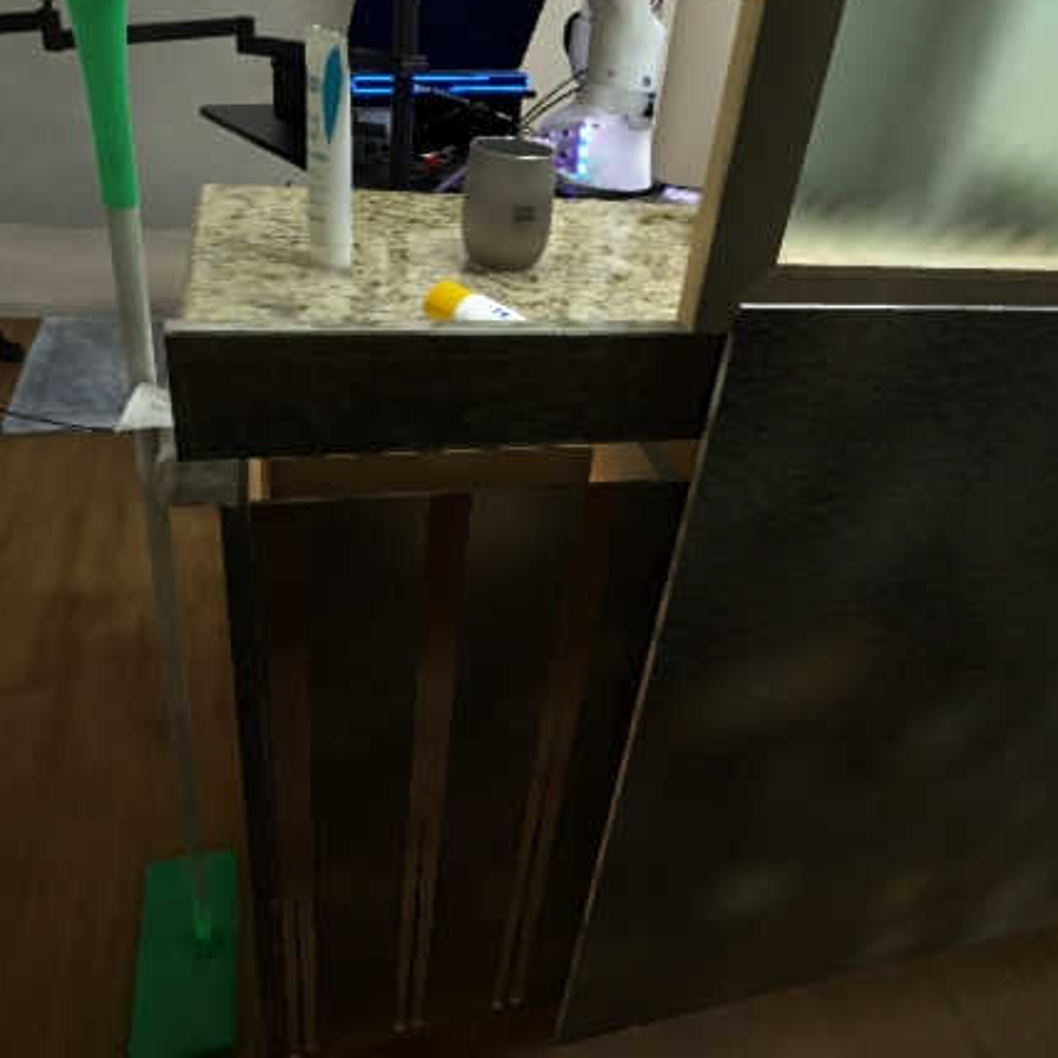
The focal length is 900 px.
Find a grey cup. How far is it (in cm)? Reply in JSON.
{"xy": [495, 242], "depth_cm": 82.4}
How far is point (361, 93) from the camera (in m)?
1.548
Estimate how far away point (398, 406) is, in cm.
54.8
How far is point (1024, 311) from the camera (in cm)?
63.5
